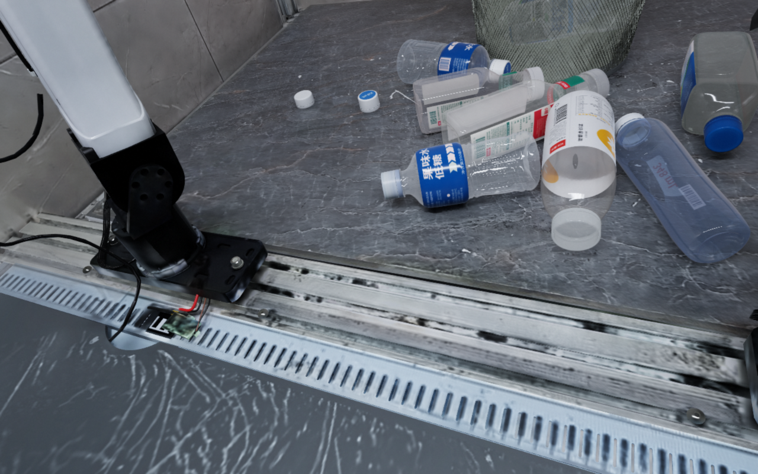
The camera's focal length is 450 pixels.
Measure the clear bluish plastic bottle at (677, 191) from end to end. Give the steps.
True span ≈ 15.9 cm
Opposite edges: (623, 126), (730, 255)
Span in pixels = √((730 − 623)² + (255 − 126)²) = 168 px
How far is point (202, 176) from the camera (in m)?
0.637
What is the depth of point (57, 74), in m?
0.331
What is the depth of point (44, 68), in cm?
32.5
